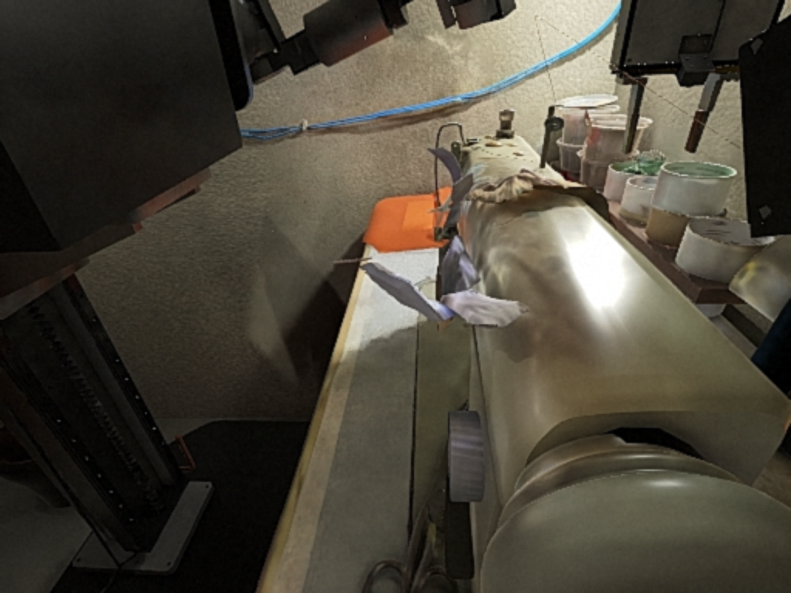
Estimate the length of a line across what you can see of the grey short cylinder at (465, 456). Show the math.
Physical size ≈ 1.7 cm
Endpoints: (448, 456), (483, 456)
Size in pixels = 483 − 448 = 35 px
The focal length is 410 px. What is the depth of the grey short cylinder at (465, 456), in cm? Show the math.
Depth = focal length × physical size / size in pixels = 410 × 1.7 / 35 = 19.9 cm
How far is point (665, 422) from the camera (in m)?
0.128
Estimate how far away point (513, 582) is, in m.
0.103
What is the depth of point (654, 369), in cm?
13.5
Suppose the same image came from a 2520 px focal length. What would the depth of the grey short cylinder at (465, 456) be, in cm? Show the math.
Depth = focal length × physical size / size in pixels = 2520 × 1.7 / 35 = 122.4 cm
